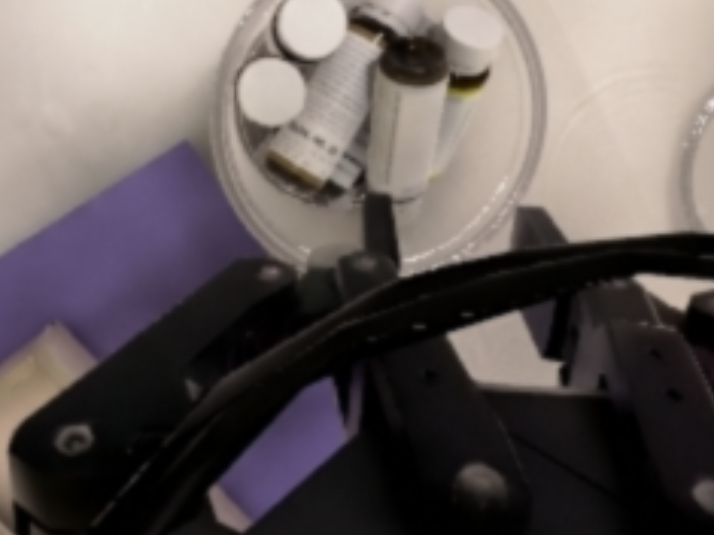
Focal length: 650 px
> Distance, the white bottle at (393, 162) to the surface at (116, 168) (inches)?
4.7in
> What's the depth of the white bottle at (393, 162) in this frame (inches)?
9.0in
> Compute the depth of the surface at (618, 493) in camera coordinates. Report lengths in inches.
3.3in
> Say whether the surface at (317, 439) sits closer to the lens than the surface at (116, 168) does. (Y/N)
N
